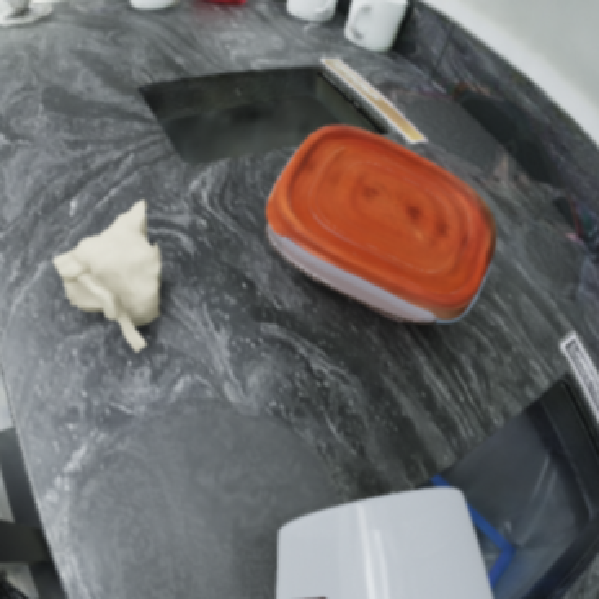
Who is nearer to the camera, the surface at <554, 495> or the food container at <408, 314>?
=> food container at <408, 314>
Tell me how far into the scene the crumpled paper at <108, 260> sits, measured from the camera. [meters] Number only.
=> 0.241
At what distance from the camera does the surface at <258, 407> appear in meters? Number only.
=> 0.255
